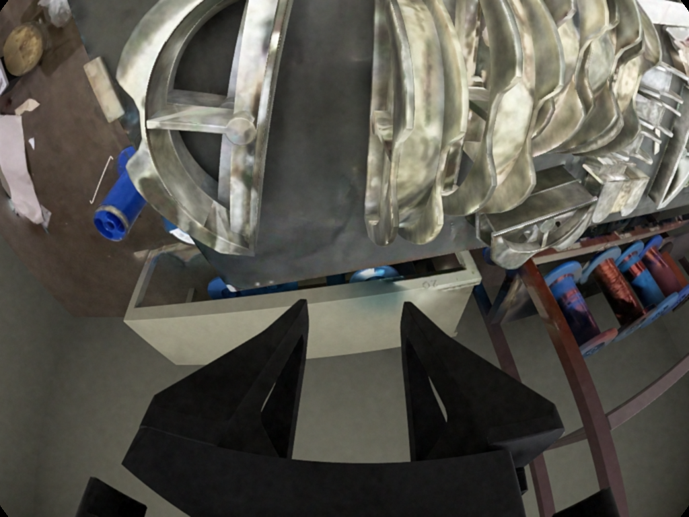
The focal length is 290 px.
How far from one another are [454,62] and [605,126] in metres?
0.112

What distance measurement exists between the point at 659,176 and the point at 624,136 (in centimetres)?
24.4

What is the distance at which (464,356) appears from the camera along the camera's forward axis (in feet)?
0.222

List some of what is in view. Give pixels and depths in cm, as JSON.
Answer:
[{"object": "curved grey metal bracket", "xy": [429, 126], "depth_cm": 12.8}]

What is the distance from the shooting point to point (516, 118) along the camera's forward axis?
0.117 metres

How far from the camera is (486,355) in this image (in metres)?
1.685

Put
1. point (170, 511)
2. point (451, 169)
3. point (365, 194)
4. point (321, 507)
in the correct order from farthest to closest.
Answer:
point (170, 511) > point (365, 194) > point (451, 169) > point (321, 507)

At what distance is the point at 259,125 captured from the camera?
131 millimetres

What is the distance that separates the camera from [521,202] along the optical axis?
0.144 m

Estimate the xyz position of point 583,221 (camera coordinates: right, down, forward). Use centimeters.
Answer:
(21.9, -3.4, 20.5)

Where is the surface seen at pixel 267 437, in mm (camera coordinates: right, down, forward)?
(-20, 46, 64)

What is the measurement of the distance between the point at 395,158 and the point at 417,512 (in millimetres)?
138

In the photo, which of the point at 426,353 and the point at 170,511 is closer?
the point at 426,353

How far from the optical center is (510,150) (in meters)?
0.132

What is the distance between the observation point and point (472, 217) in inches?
10.45

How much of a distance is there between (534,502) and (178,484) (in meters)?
1.992

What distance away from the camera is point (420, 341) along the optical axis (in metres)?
0.085

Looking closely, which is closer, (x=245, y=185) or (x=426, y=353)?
(x=426, y=353)
